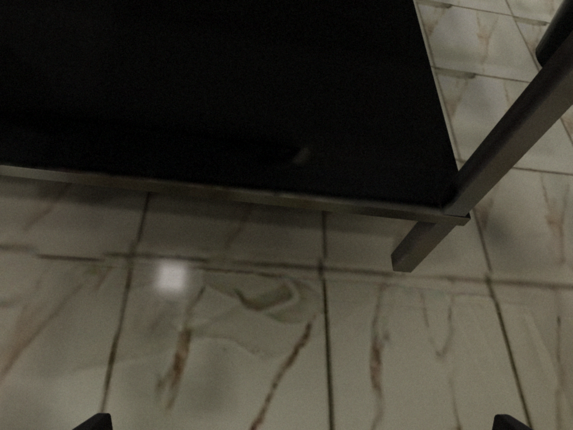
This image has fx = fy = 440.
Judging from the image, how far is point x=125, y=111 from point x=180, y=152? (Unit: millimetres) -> roughly 147 millimetres
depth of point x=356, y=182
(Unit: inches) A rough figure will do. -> roughly 35 inches
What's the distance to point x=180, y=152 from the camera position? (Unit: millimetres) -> roughly 846 millimetres
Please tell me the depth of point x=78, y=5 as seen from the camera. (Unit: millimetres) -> roughly 1022 millimetres
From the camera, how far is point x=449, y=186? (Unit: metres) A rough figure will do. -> roughly 0.87 metres
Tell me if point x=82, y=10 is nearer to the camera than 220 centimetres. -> yes
